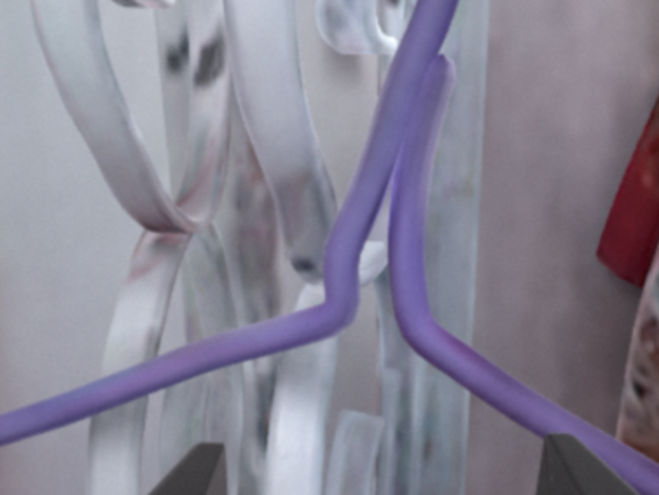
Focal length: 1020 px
range offset the point at [654, 352] behind the point at [415, 118] = 23.7 cm
range offset the point at [37, 418] behind the point at [408, 146] = 3.2 cm
range offset the point at [44, 420] behind the point at [584, 480] = 7.8 cm
depth at the purple hanger at [408, 121] = 13.8 cm
direct distance the purple hanger at [408, 121]–the point at [408, 146] = 0.3 cm
the point at [411, 149] depth estimate = 13.9 cm
